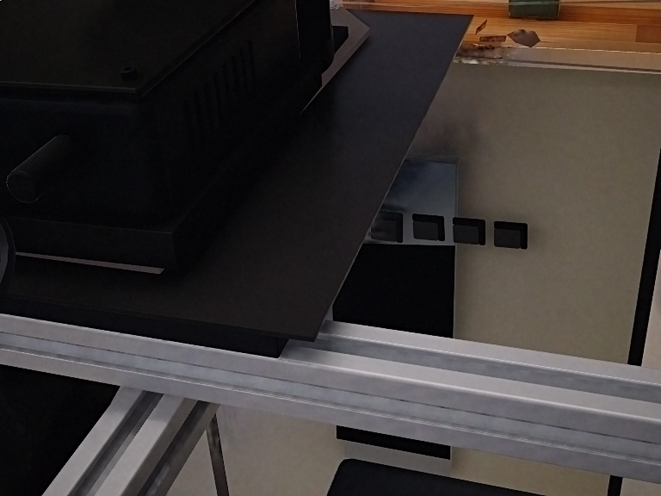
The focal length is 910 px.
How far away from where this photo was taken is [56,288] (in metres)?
0.249

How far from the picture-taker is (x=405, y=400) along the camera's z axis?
23.8 cm

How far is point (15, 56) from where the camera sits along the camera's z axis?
0.254m

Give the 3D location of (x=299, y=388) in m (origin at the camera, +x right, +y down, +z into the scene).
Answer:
(-0.008, 0.038, 0.246)

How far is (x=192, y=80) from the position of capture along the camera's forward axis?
250 millimetres

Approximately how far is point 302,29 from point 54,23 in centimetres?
10.5

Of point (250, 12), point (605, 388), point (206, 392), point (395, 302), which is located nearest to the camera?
point (605, 388)

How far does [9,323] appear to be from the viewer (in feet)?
0.855

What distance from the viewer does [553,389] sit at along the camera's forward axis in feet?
0.723

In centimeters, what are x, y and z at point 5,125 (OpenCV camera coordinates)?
(-8.6, -3.3, 24.2)

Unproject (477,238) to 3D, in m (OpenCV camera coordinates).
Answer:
(0.097, -0.007, 0.601)

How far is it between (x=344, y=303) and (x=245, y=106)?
387mm

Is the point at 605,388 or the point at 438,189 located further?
the point at 438,189

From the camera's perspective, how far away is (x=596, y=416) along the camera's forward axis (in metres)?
0.214

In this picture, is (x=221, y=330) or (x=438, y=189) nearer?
(x=221, y=330)

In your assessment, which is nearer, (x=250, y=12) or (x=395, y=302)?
(x=250, y=12)

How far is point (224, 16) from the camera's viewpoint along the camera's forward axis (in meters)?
0.273

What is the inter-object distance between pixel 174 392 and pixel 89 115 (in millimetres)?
79

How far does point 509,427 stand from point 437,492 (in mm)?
107

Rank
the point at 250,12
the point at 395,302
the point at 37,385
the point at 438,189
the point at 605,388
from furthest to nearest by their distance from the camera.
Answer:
the point at 37,385 → the point at 395,302 → the point at 438,189 → the point at 250,12 → the point at 605,388

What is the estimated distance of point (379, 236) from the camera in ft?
2.045

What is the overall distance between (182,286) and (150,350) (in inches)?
0.78

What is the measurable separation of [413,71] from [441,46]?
0.032 meters
